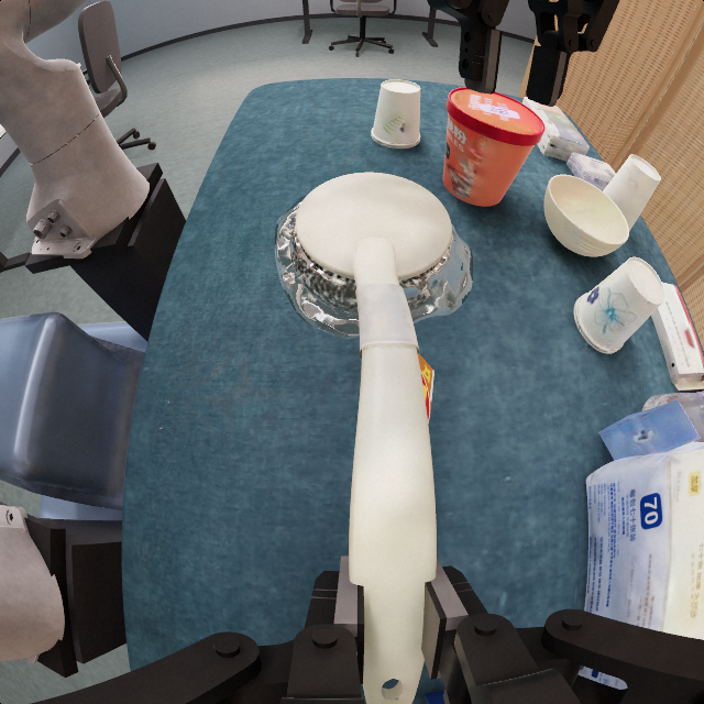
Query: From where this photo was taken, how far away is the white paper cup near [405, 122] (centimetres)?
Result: ~39.4 centimetres
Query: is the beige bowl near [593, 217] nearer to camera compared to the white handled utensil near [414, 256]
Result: Nope
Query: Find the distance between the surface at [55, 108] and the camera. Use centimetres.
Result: ~19.4 centimetres
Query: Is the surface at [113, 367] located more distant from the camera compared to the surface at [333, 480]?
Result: Yep
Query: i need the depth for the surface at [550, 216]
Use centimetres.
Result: ~33.0 centimetres
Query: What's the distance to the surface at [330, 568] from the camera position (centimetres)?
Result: ~22.8 centimetres
